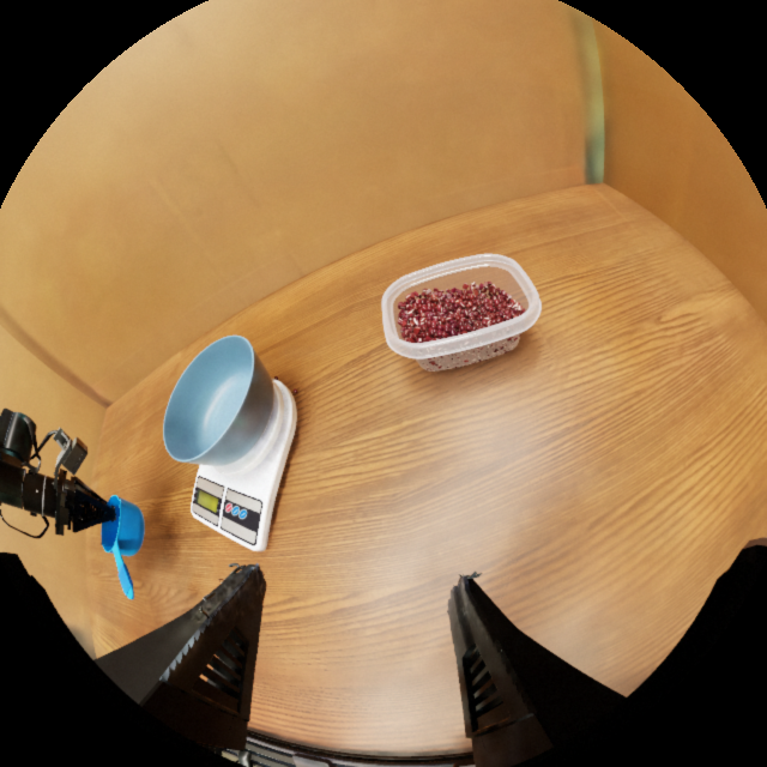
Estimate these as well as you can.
the blue scoop from fingertips, gripper axes (meters; use signs: + is right and down and forward): -0.326, 0.159, 0.102
the bowl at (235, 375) L-R distance from jaws (meters; count right as positive): -0.200
forward TCP travel left to the surface at (374, 616) (meters): 0.076
TCP to the clear plastic container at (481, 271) along tool axis (meters): 0.268
